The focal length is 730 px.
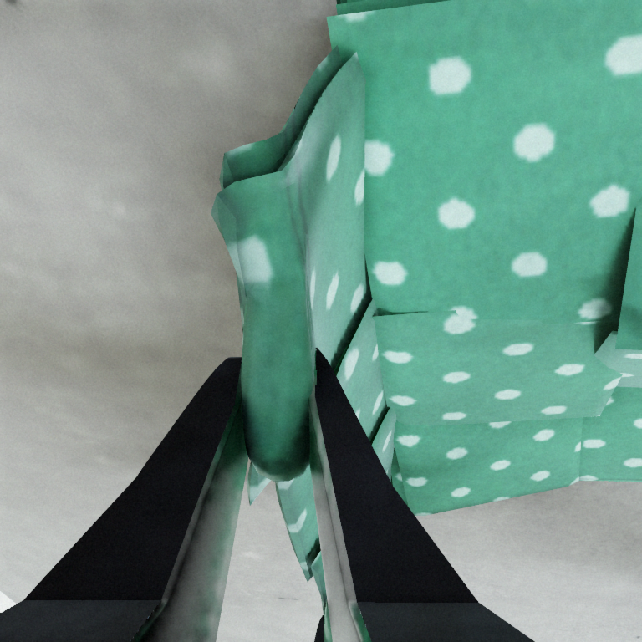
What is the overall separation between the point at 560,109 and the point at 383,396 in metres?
0.13

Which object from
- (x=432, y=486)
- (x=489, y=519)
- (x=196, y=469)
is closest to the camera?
(x=196, y=469)

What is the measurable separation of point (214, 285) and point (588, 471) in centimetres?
18.6

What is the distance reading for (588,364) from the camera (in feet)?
0.75

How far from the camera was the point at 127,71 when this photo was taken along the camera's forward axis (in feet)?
0.72

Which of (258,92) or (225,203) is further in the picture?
(258,92)

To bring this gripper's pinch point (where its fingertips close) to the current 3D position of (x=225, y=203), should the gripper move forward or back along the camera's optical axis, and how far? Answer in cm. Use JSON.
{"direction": "back", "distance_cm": 2.9}

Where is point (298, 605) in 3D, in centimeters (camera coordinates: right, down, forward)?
(-1.7, 21.6, 55.0)

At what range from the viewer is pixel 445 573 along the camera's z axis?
95mm

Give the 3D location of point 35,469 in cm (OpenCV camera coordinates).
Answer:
(-17.4, 9.0, 44.2)

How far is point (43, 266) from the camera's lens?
0.29m

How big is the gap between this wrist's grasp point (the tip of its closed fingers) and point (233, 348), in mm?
177

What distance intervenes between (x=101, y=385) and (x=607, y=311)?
0.25 meters

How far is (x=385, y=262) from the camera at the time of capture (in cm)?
19.1

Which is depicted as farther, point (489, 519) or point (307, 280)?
point (489, 519)

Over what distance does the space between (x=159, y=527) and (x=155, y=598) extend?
12mm

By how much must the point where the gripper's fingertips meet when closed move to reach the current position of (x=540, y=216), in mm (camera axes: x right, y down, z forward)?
(61, -35, 34)

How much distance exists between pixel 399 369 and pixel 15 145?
0.15 meters

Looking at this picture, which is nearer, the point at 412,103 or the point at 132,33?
the point at 412,103

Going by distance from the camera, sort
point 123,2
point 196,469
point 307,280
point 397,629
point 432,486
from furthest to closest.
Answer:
point 432,486, point 123,2, point 307,280, point 196,469, point 397,629

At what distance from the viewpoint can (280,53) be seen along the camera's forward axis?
20.7cm

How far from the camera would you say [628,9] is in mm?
140

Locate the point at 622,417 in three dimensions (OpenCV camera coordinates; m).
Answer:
(0.118, 0.038, 0.285)

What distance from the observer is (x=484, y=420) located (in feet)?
0.89

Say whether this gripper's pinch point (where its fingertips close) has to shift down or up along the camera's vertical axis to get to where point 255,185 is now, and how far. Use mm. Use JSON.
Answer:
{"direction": "up", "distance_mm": 31}

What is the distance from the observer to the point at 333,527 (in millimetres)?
102
